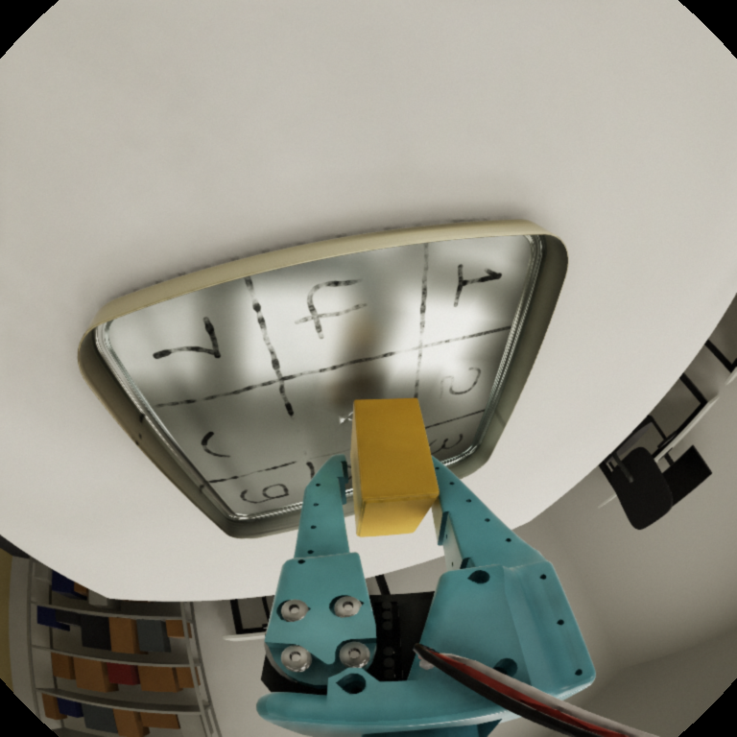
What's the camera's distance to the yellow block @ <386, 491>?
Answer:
9.4 centimetres.
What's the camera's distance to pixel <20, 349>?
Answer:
7.3 centimetres.
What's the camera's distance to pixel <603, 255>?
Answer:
12.9 centimetres.
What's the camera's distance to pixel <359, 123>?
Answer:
7.0 centimetres.
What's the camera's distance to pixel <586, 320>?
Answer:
16.2 centimetres.
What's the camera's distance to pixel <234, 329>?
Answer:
10.1 centimetres.
